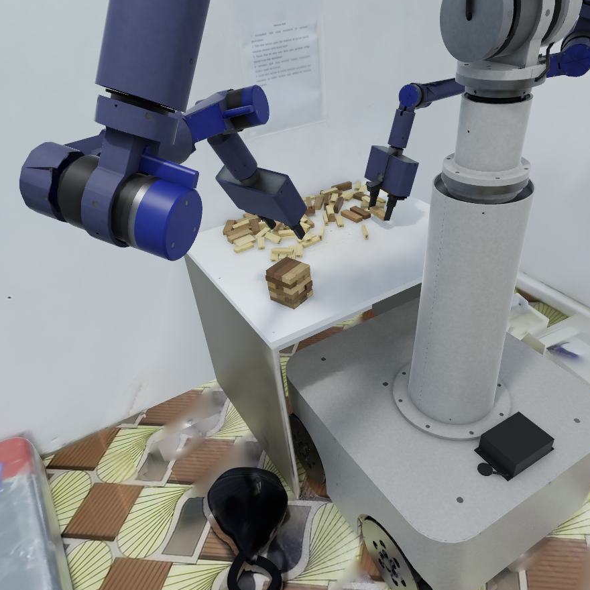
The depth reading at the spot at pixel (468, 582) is 94.6 centimeters.
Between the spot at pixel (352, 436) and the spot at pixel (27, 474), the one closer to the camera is the spot at pixel (352, 436).
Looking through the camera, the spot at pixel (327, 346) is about 126.4 centimeters away.
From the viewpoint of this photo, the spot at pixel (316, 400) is 111.5 centimeters away.
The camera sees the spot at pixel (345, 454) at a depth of 100.7 centimeters.
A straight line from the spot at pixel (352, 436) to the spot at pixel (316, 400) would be 12.8 centimeters long.
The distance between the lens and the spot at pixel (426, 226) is 130.7 centimeters.
